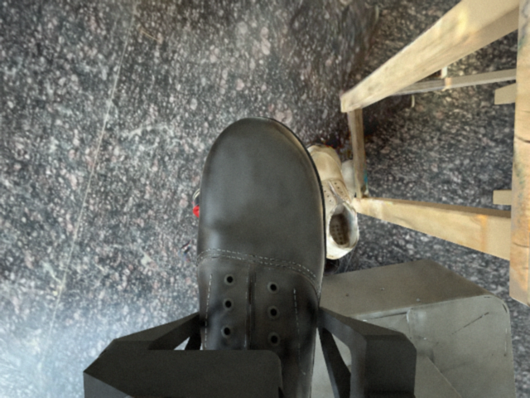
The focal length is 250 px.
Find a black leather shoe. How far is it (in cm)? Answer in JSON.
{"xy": [256, 303], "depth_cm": 14.4}
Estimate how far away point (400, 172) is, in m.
0.692
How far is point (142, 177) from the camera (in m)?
0.712
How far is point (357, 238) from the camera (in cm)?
47.6
